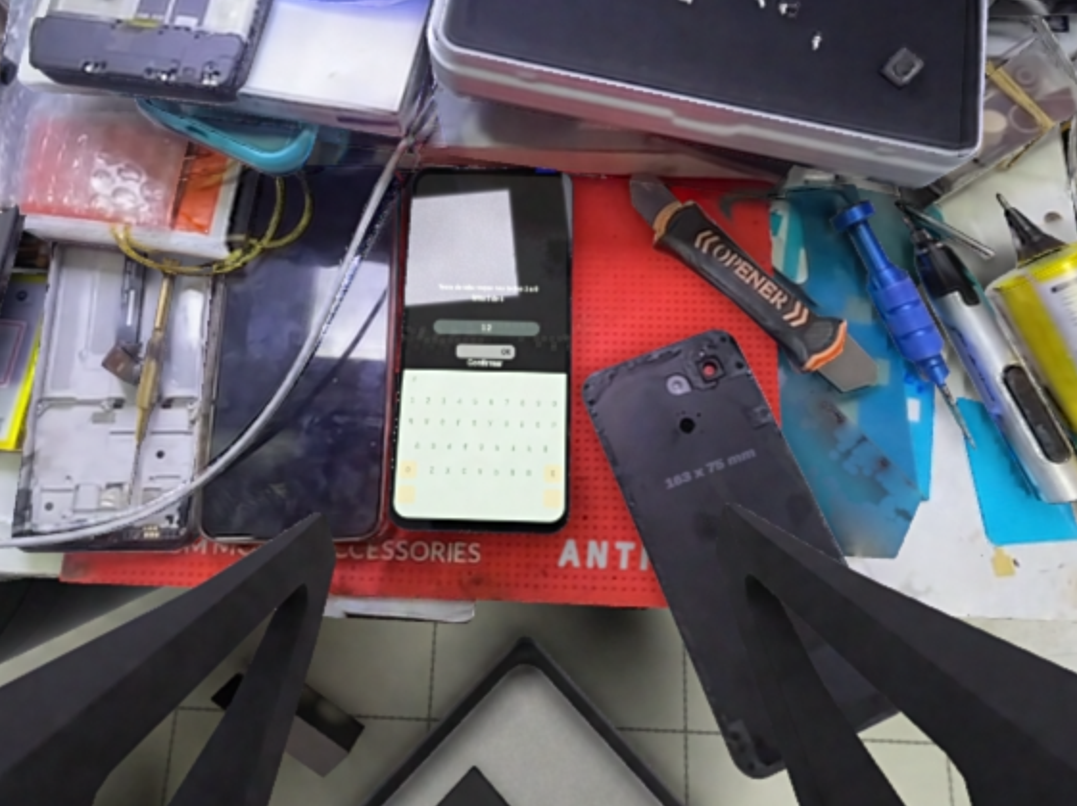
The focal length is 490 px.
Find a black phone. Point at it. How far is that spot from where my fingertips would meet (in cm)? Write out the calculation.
Where the fingertips would meet: pixel (525, 534), depth ≈ 11.3 cm
Black phone: pixel (507, 455), depth ≈ 20.5 cm
Ahead = object depth - fingertip depth = 20.5 - 11.3 = 9.2 cm
Right of the fingertips ≈ -0.7 cm
Down from the fingertips ≈ -0.2 cm
Distance = √(ahead² + right² + down²) = √(9.2² + (-0.7)² + (-0.2)²) = 9.2 cm
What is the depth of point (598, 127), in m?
0.190
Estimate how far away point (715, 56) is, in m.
0.179
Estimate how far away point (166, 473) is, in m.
0.204
